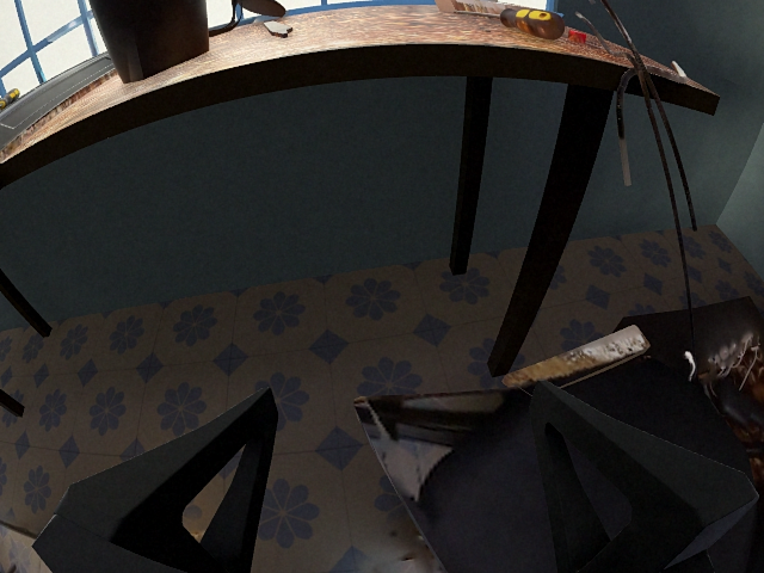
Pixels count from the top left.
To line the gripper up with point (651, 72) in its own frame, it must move 17 cm up.
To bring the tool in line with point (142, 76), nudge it left.
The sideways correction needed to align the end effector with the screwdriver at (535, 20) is 14 cm to the right.
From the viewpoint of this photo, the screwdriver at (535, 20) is 27 cm away.
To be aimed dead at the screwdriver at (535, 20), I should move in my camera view up.
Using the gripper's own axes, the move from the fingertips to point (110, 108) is 25 cm to the left, 13 cm up and 17 cm forward.
